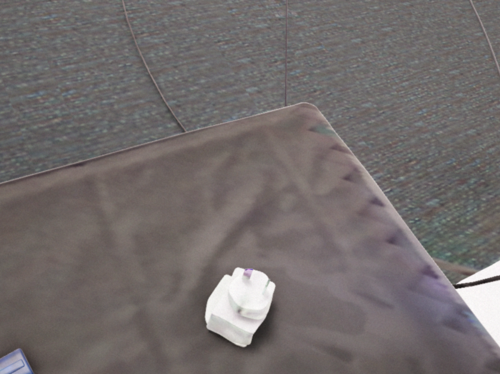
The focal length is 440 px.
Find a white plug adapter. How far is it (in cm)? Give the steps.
Location: (238, 322)
Endpoints: (221, 335), (257, 270)
Span in pixels = √((257 - 221)² + (335 - 270)²) = 74 px
Real span ≈ 6.1 cm
Distance = focal length × real span / span in pixels = 440 × 6.1 / 74 = 36.3 cm
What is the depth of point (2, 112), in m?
1.115
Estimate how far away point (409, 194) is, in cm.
124.2
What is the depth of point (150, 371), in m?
0.330
